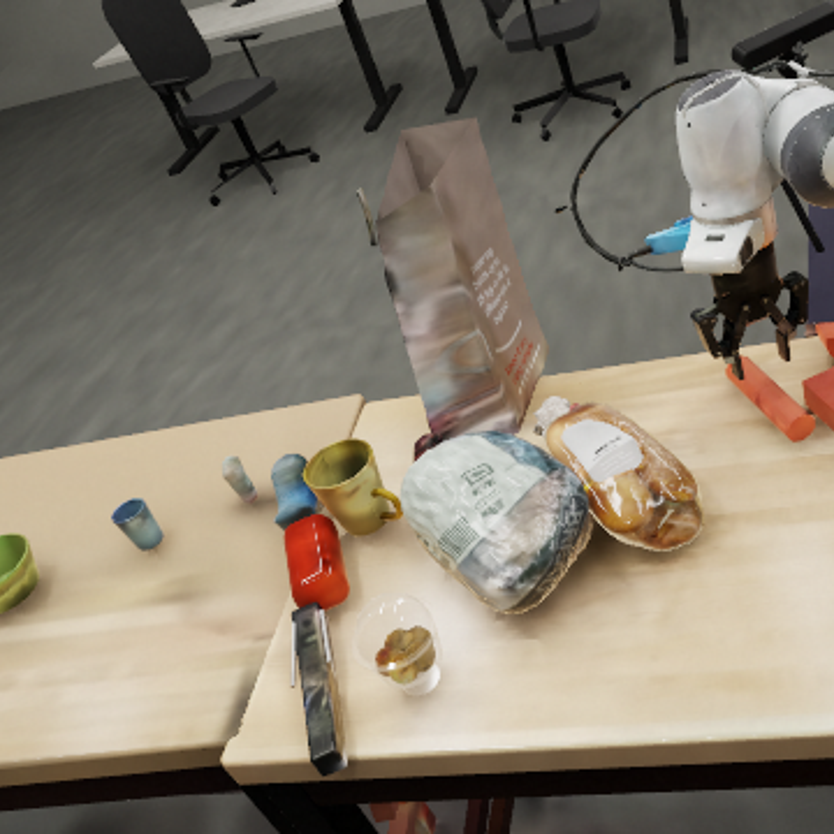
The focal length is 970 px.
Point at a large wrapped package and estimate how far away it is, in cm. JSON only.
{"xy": [450, 503], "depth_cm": 106.5}
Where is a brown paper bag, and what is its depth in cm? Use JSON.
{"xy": [471, 300], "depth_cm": 121.2}
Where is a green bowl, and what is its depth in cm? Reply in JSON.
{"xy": [5, 568], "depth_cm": 134.8}
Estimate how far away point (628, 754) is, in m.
0.91
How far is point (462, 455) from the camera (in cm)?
111.6
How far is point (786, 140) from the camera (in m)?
0.95
